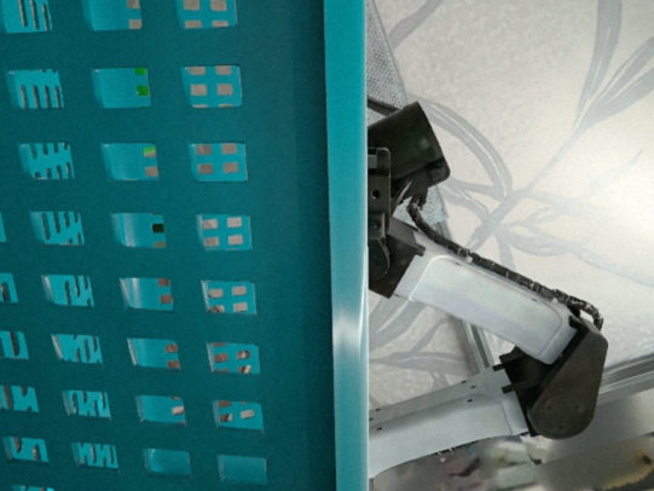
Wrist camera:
Operator: Distance of the point at (277, 300) from the lens?
a) 84.5 centimeters
b) 8.3 centimeters
c) 39.0 centimeters
d) 18.0 centimeters
Robot: b
Operator: Given 200 centimeters, is the point at (646, 344) nearer the camera than that?
a) Yes
b) No
Robot: a
Operator: depth of the point at (119, 417)
a) 2.8 centimeters
b) 6.3 centimeters
c) 4.2 centimeters
d) 9.4 centimeters
Robot: d
